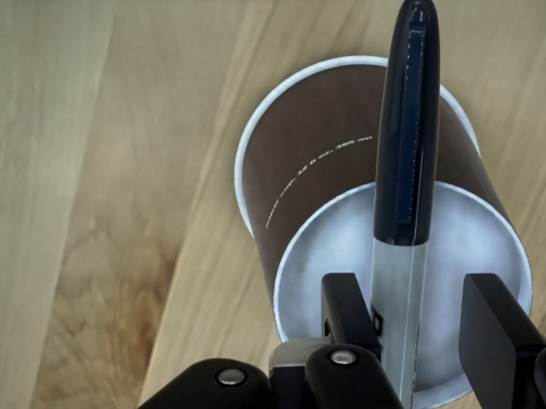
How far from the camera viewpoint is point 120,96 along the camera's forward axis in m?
0.28

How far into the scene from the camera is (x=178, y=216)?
0.949 ft

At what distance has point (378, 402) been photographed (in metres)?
0.11

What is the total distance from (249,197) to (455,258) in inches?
3.21

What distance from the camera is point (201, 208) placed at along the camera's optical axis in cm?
28.8

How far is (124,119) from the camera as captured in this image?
0.911 feet

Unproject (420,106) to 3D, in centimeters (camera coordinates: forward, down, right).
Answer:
(15.6, -2.0, 3.0)

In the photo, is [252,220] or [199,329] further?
[199,329]

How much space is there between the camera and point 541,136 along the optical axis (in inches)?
11.02

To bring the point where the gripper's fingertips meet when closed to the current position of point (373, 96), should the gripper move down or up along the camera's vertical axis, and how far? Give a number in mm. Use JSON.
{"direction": "up", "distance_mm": 57}

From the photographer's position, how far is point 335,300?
0.502 feet

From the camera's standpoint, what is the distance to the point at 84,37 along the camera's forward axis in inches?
10.58

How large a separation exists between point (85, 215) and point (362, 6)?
126mm

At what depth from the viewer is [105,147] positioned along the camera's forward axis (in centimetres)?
28.1

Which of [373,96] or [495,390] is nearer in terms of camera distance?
[495,390]

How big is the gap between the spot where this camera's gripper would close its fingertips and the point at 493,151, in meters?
0.13

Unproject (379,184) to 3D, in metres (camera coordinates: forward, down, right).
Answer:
(0.164, -0.004, 0.023)

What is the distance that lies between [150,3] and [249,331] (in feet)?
0.43

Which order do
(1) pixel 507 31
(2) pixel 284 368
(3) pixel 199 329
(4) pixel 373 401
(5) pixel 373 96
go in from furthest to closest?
(3) pixel 199 329 > (1) pixel 507 31 > (5) pixel 373 96 > (2) pixel 284 368 > (4) pixel 373 401

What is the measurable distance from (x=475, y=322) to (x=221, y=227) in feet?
0.48

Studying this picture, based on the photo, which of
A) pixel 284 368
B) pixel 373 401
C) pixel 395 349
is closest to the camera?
pixel 373 401

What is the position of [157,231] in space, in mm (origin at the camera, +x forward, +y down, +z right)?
(291, 10, -44)

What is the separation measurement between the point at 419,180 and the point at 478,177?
0.125ft

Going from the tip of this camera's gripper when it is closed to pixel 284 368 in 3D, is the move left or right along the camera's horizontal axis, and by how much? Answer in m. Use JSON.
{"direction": "left", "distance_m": 0.028}

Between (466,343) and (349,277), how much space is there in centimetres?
3.0

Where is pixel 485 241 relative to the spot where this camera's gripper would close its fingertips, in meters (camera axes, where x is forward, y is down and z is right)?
(0.014, -0.015, 0.021)

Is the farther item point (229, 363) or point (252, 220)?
point (252, 220)
